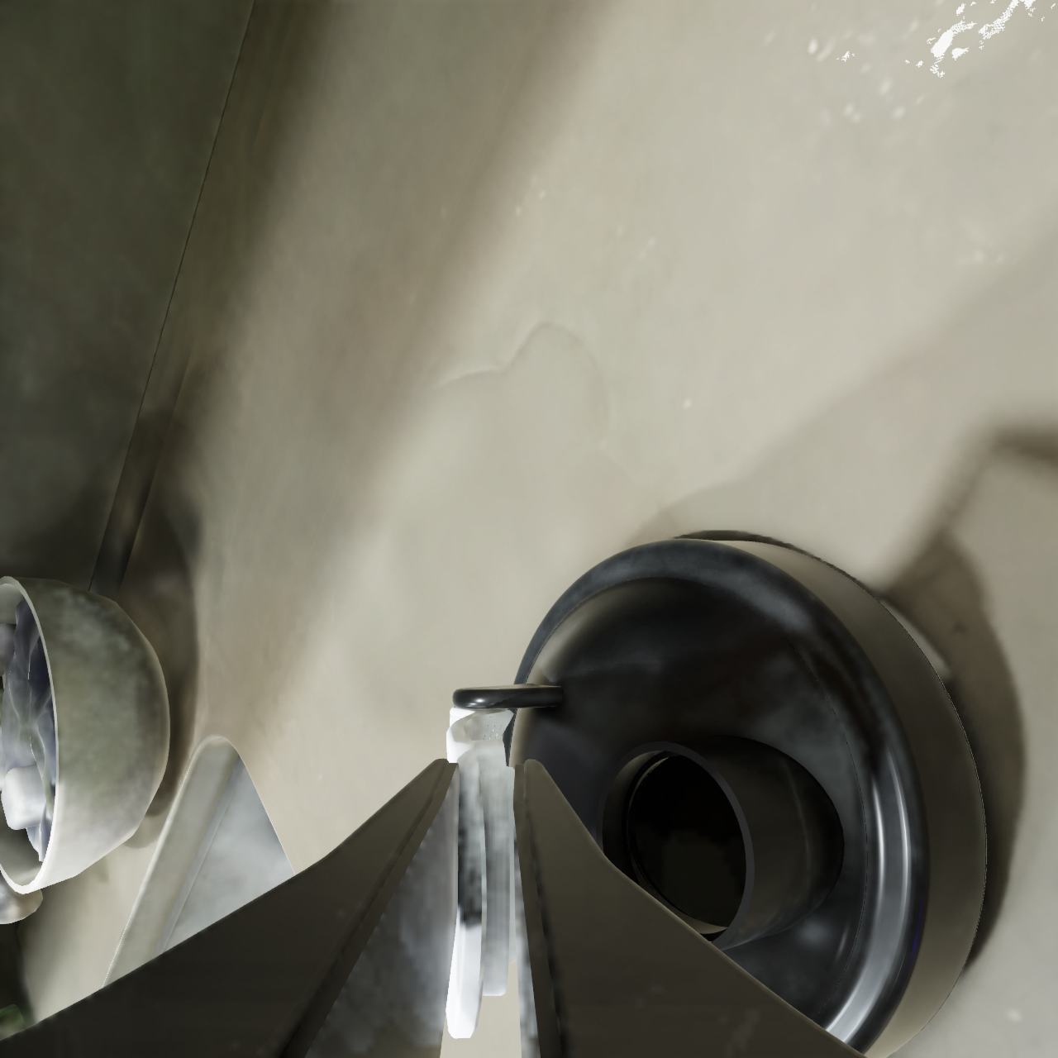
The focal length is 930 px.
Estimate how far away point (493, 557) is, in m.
0.235
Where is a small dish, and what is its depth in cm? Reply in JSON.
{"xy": [90, 757], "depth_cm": 34.1}
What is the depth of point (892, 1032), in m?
0.138
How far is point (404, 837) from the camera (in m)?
0.074
